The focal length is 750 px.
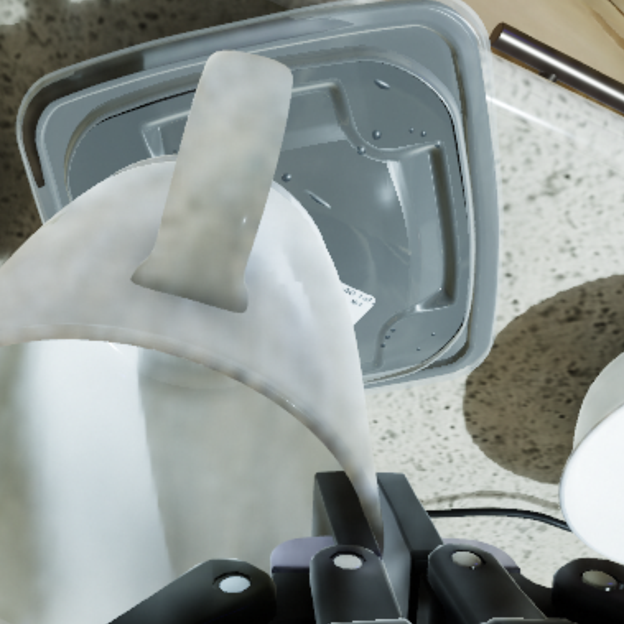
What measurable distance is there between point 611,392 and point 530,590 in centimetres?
24.4

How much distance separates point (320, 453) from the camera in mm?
202

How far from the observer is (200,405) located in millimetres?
242

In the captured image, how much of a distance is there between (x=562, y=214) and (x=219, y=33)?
0.601ft

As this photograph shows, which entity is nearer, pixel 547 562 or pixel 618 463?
pixel 618 463

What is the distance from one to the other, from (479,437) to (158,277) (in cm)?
33.5

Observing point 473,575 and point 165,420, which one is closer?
point 473,575

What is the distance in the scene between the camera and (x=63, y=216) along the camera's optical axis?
0.553 feet

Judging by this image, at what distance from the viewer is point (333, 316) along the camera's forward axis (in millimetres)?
166

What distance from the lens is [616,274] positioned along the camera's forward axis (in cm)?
36.4

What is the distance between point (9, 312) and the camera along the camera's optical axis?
0.126 meters

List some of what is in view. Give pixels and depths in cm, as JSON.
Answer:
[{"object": "plastic container", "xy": [249, 37], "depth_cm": 22.9}]

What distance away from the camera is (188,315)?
0.418ft

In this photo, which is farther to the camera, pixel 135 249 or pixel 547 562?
pixel 547 562

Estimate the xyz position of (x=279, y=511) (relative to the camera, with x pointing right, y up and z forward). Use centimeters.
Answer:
(-0.9, -5.4, 20.4)

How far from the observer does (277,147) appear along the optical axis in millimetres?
128

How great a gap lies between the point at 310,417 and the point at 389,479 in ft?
0.138

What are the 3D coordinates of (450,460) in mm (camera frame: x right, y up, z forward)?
(78, -86, 445)
